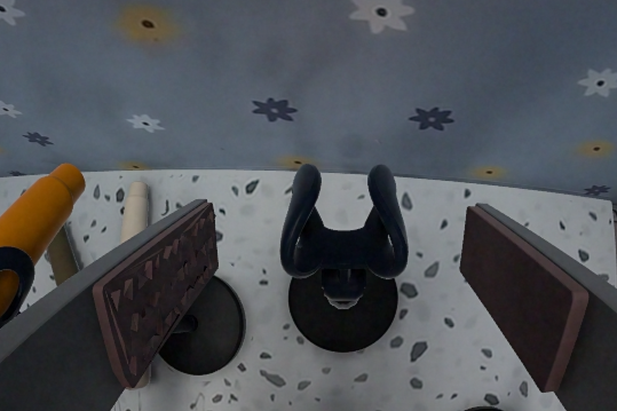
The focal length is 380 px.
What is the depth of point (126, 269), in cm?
5.3
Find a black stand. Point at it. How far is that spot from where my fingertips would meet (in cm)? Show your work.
Where the fingertips would meet: at (340, 236), depth ≈ 10.1 cm
Black stand: at (341, 295), depth ≈ 14.4 cm
Ahead = object depth − fingertip depth = 14.4 − 10.1 = 4.3 cm
Right of the fingertips ≈ -0.1 cm
Down from the fingertips ≈ 2.1 cm
Distance = √(ahead² + right² + down²) = √(4.3² + (-0.1)² + 2.1²) = 4.8 cm
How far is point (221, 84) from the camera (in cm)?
25.3
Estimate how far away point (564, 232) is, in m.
0.411
